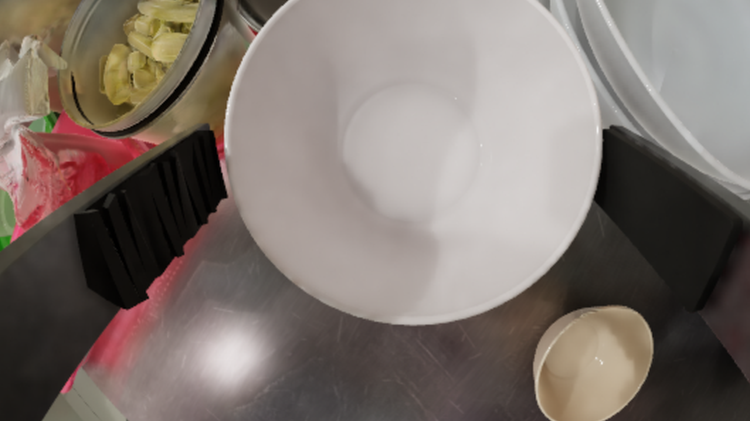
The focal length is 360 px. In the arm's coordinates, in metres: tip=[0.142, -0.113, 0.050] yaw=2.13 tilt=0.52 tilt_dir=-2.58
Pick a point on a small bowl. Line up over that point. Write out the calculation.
Small bowl: pixel (488, 159)
Spot straight below the gripper: (409, 176)
Gap right in the picture: about 0.027 m
Gap up in the picture: about 0.005 m
Picture right, in the arm's axes = (cos(yaw), sin(yaw)) = (cos(2.13), sin(2.13)) = (-0.531, 0.848)
Picture up, in the arm's axes = (-sin(yaw), cos(yaw)) = (-0.848, -0.531)
Move = gap right * picture right + gap up * picture up = 0.027 * (-0.531, 0.848) + 0.005 * (-0.848, -0.531) = (-0.019, 0.020) m
Goal = tip + move = (0.142, -0.113) + (-0.019, 0.020) = (0.123, -0.093) m
Length of the move = sqrt((-0.019)^2 + 0.020^2) = 0.028 m
Lined up before moving (within 0.02 m)? 0.028 >= 0.02, so no
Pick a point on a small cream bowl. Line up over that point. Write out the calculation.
Small cream bowl: pixel (586, 357)
Spot straight below the gripper: (409, 176)
Gap right in the picture: about 0.140 m
Gap up in the picture: about -0.131 m
Picture right, in the arm's axes = (cos(yaw), sin(yaw)) = (cos(2.13), sin(2.13)) = (-0.531, 0.848)
Picture up, in the arm's axes = (-sin(yaw), cos(yaw)) = (-0.848, -0.531)
Move = gap right * picture right + gap up * picture up = 0.140 * (-0.531, 0.848) + (-0.131) * (-0.848, -0.531) = (0.037, 0.188) m
Goal = tip + move = (0.142, -0.113) + (0.037, 0.188) = (0.179, 0.075) m
Length of the move = sqrt(0.037^2 + 0.188^2) = 0.192 m
Lined up before moving (within 0.02 m)? 0.192 >= 0.02, so no
